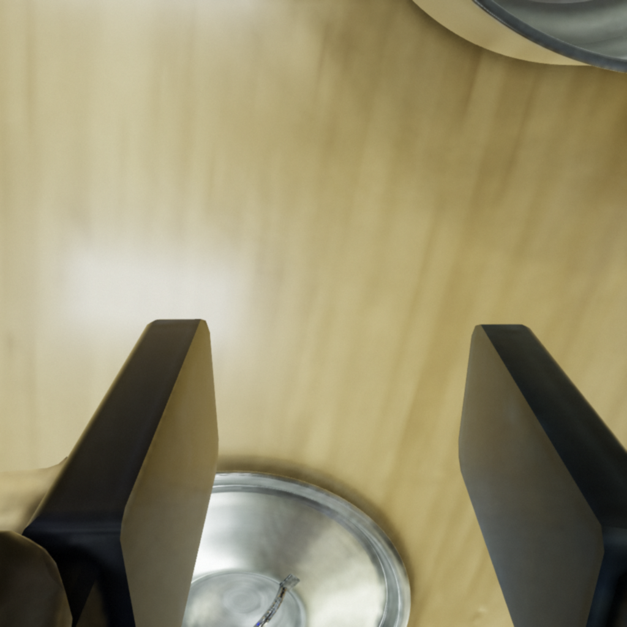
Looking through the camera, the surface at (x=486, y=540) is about seven centimetres away.
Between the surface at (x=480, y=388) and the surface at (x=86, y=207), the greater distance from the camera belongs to the surface at (x=86, y=207).
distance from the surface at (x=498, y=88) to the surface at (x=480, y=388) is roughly ten centimetres
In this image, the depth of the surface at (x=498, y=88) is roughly fifteen centimetres.
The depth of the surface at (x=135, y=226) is sixteen centimetres.
